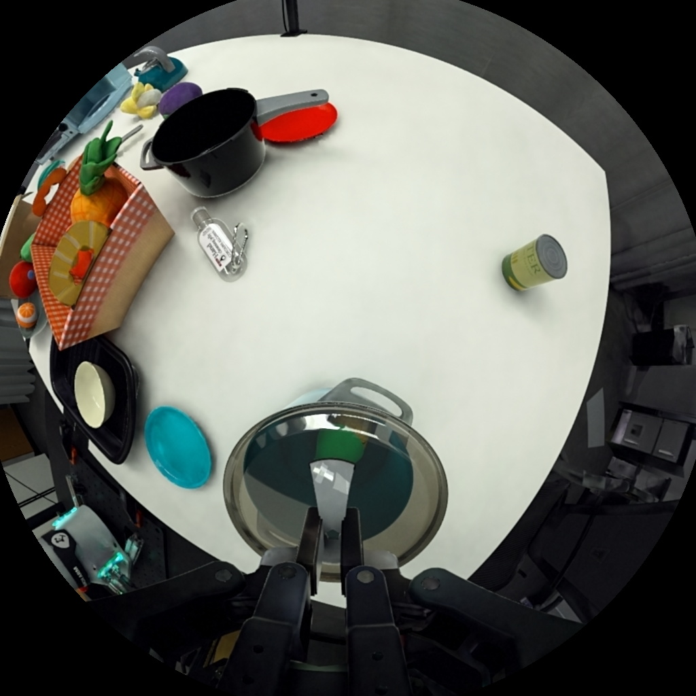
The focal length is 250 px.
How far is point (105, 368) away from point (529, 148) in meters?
0.689

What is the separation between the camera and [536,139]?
0.225 metres

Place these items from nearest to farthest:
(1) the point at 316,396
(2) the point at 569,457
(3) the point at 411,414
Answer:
(3) the point at 411,414 < (1) the point at 316,396 < (2) the point at 569,457

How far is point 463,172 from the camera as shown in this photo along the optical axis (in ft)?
0.740

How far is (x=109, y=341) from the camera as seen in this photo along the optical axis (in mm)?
199

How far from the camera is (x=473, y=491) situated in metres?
0.225

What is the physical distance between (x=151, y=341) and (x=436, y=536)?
0.400 m

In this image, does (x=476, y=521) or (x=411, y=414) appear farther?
(x=476, y=521)

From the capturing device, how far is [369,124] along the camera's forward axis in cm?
22.6

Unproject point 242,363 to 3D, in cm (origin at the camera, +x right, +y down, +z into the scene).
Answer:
(-10.1, 1.5, 22.6)

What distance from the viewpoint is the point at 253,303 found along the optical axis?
0.226m

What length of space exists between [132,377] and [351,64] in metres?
0.556

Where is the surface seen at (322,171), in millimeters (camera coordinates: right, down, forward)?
(-28, -191, 226)

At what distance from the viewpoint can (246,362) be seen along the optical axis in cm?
22.6

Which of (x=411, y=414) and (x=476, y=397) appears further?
(x=476, y=397)

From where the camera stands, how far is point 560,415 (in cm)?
22.5

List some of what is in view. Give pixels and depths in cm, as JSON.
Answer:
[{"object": "checkered box", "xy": [112, 264], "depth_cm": 15.5}, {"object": "cream bowl", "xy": [92, 397], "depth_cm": 20.9}, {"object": "teal plate", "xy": [182, 455], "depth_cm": 22.3}, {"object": "black pot", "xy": [213, 141], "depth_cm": 21.2}]

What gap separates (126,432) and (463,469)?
0.375m
